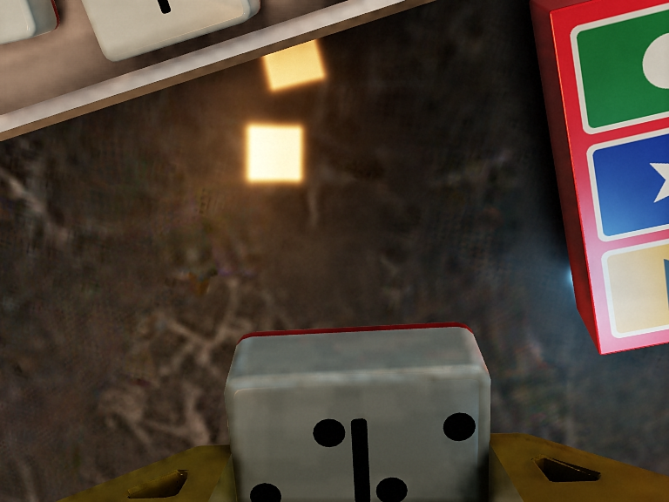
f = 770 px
1. Give me the range from the camera to the spot at (198,248).
[A] 0.170 m
[B] 0.323 m
A
2. Measure how far the spot at (420,264) and the spot at (317,195) are from each other. Use m.
0.027 m
3. So how far away from us is the spot at (317,195) in this picture?
[A] 0.084 m
[B] 0.163 m
[C] 0.319 m
[D] 0.623 m
B
4. Give me the direct distance from the spot at (625,331) to the spot at (266,463).
[A] 0.162 m
[B] 0.091 m
B
5. Next, the distance between the spot at (533,186) and the spot at (534,321).
[A] 0.059 m
[B] 0.032 m
B
